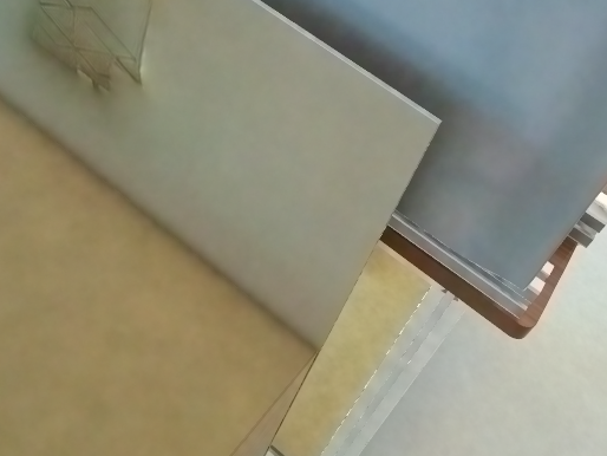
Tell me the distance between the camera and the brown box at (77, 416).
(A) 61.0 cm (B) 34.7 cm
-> A
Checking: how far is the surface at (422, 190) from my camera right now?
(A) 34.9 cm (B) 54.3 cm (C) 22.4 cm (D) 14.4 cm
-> B
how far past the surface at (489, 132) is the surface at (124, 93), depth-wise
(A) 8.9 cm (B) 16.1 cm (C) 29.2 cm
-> B
